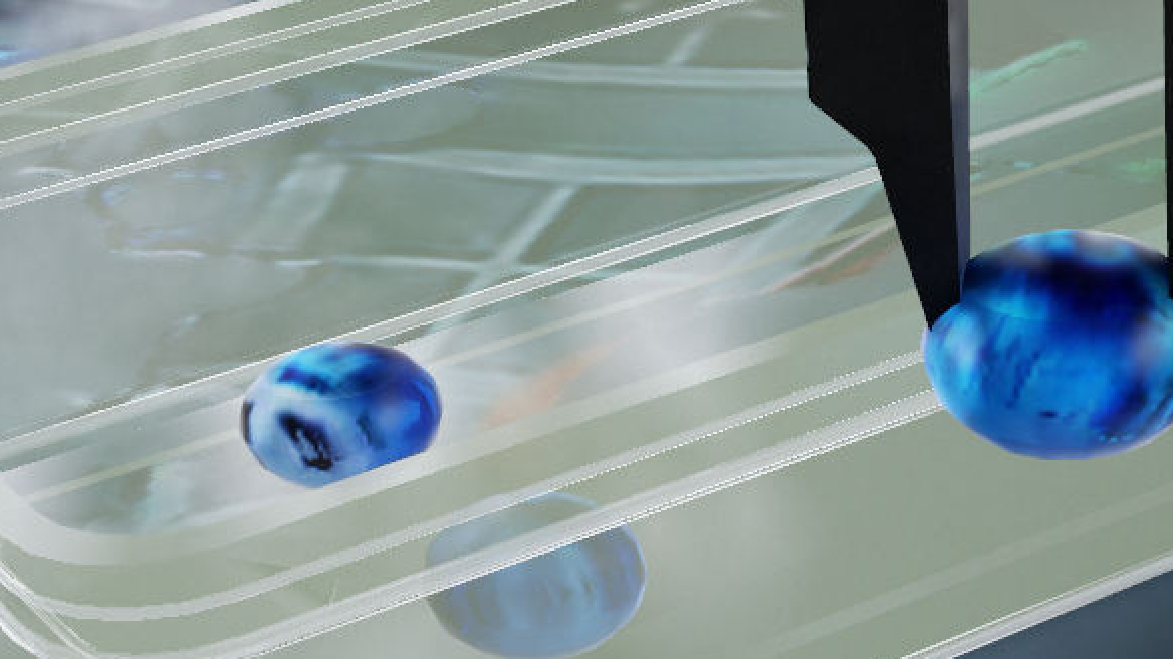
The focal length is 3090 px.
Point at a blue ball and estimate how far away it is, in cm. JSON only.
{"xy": [1059, 312], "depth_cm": 28.1}
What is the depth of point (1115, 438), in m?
0.282
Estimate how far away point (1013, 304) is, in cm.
28.3
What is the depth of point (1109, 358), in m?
0.279
